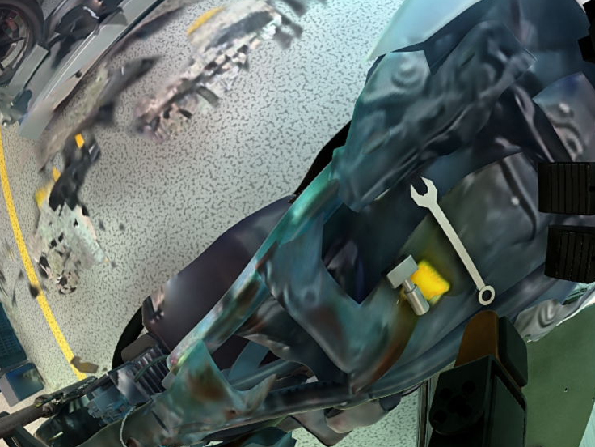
Estimate the distance between the camera and the spot at pixel 506,368.
a: 73 mm
b: 123 mm
a
I'd like to know the distance between the spot at pixel 506,368 and the silver flat wrench at 432,206.
a: 63 mm
b: 291 mm
c: 135 mm
d: 29 mm
c
For my depth test, please say which of the silver flat wrench at 432,206 and the spot at pixel 284,371 is the farther object.
a: the spot at pixel 284,371
b: the silver flat wrench at 432,206
a
does the spot at pixel 82,401 exceed 200 mm in distance from the camera
a: No
b: Yes
b
